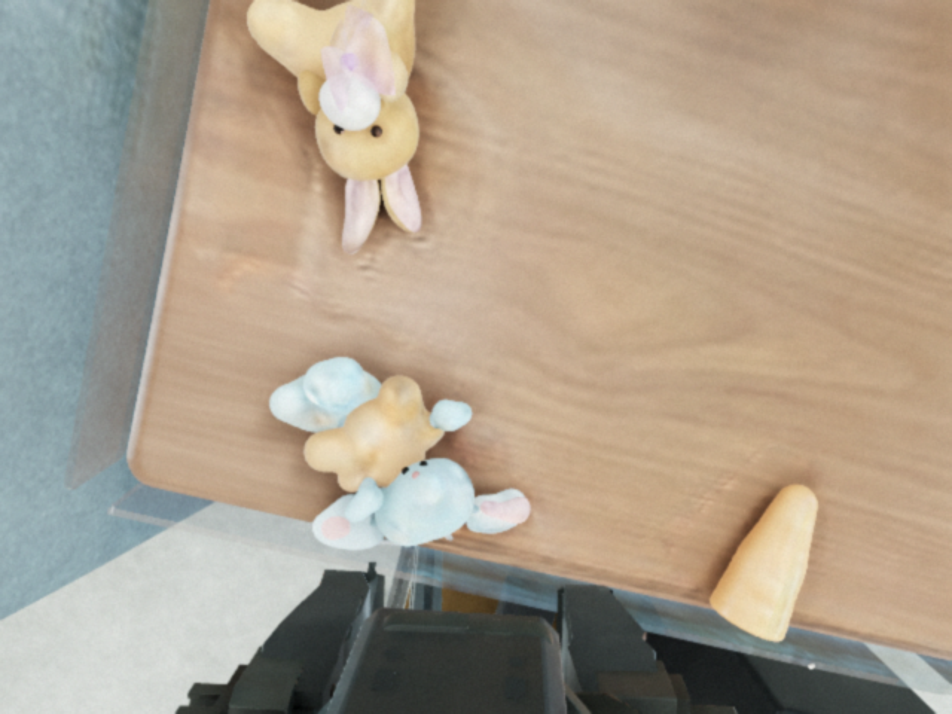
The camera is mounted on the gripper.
Prompt: Tell me how to nudge the arm so it's aiming right at point (946, 656). Answer in inches.
Response: 8.2 in right and 3.8 in down

Prompt: Tell me how to nudge the arm so it's aiming right at the toy bunny seen at (356, 42). Answer in inches.
Response: 1.4 in left and 5.8 in up

Prompt: Tell me how to nudge the arm so it's aiming right at point (488, 11). Answer in inches.
Response: 0.3 in right and 6.6 in up

Prompt: Which of the carrot and the light blue plush toy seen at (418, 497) is closer to the fingertips of the robot arm?
Response: the light blue plush toy

Prompt: how much to nudge the hand left or right for point (585, 531)
Answer in inches.
Response: 1.9 in right

Prompt: From the camera, how far is point (946, 656), in inches?
Response: 12.3 in

Prompt: Please estimate how far the toy bunny seen at (356, 42) lies ahead of the gripper tips along its pointing axis. Answer in inches.
Response: 3.5 in

